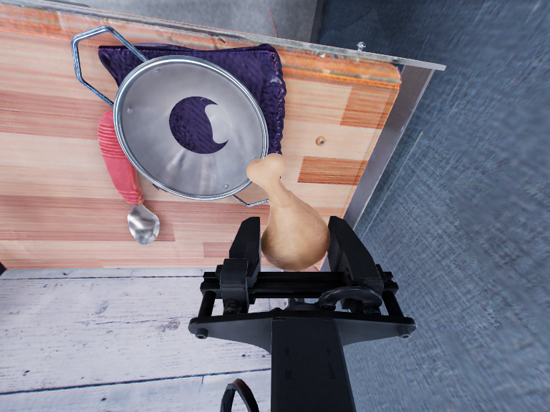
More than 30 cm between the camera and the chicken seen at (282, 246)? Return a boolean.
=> False
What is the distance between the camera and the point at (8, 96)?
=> ~15.3 cm.
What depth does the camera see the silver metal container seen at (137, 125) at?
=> ~14.9 cm.
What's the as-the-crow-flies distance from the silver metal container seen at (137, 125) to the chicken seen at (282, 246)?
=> ~12.6 cm.
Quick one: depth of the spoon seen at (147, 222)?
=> ~23.1 cm.
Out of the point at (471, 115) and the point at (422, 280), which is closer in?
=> The point at (471, 115).
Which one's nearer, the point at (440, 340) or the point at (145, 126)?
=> The point at (145, 126).
